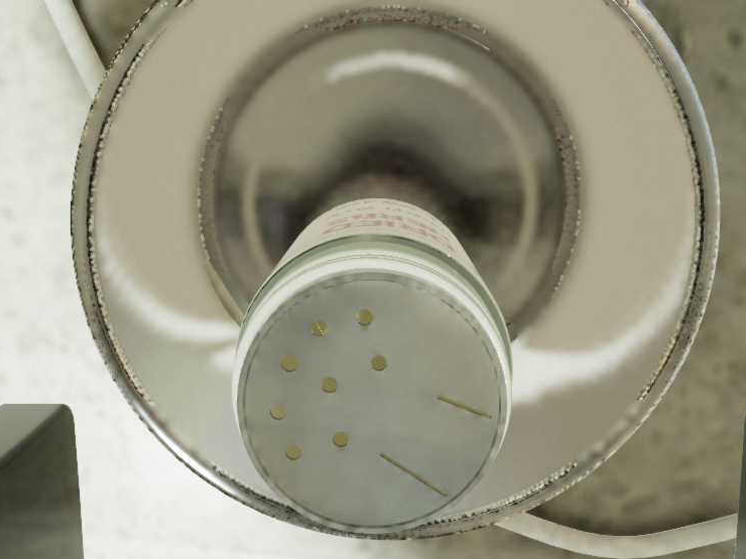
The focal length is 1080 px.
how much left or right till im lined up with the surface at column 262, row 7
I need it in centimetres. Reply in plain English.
The lateral offset of the surface at column 262, row 7 from the gripper fingertips is 2.6cm to the left.
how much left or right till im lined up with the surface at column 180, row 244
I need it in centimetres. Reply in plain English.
The lateral offset of the surface at column 180, row 244 from the gripper fingertips is 4.7cm to the left.
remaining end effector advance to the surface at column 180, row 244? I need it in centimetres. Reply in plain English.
Along where the gripper points, the separation between its tips and the surface at column 180, row 244 is 12.1cm.
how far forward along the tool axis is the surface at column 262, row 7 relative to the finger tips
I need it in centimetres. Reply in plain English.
The fingertips would draw even with the surface at column 262, row 7 after a forward move of 10.0cm.
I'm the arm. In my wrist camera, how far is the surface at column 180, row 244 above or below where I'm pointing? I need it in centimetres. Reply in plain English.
In the gripper frame, the vertical correction needed to align with the surface at column 180, row 244 is 1.5cm up.
